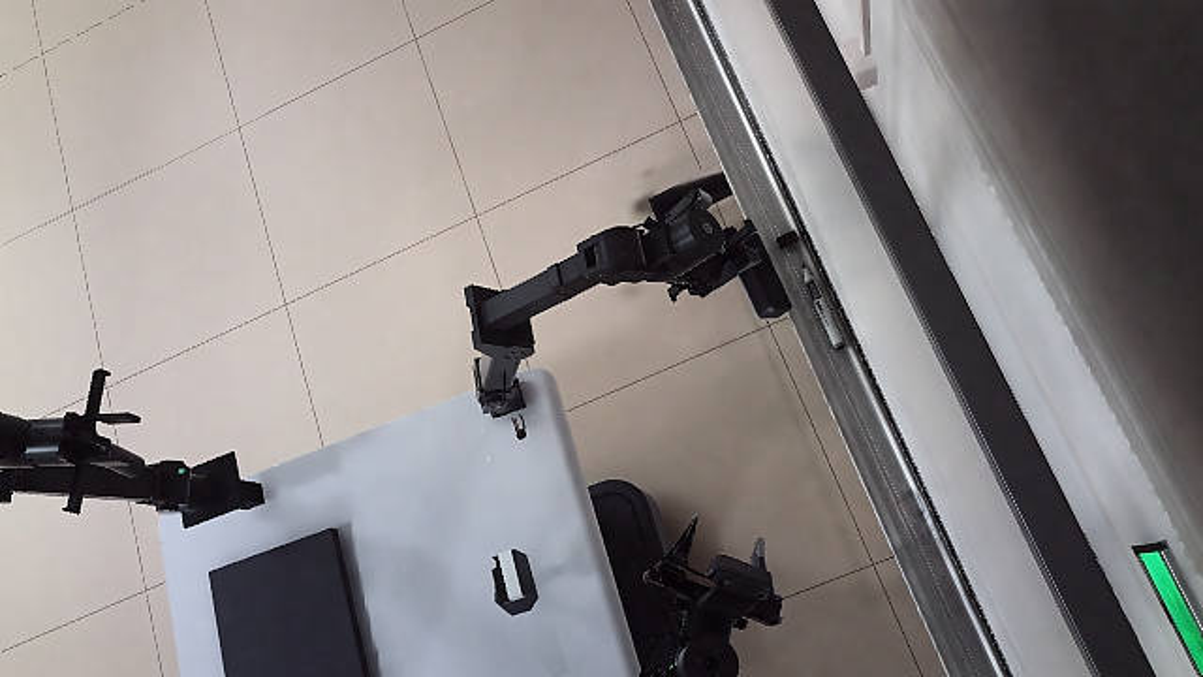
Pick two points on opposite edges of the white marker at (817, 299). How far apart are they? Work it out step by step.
True size ≈ 13.7 cm
Opposite edges: (802, 265), (841, 349)
Apparent size = √((841 - 802)² + (349 - 265)²) = 93 px
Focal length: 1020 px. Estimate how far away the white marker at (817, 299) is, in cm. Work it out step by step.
Depth = focal length · true size / apparent size = 1020 · 13.7 / 93 = 150.3 cm
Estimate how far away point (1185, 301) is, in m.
1.104
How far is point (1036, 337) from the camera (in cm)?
179.1
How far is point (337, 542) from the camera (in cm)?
179.1
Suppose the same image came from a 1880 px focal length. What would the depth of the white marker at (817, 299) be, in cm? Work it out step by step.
Depth = focal length · true size / apparent size = 1880 · 13.7 / 93 = 276.9 cm
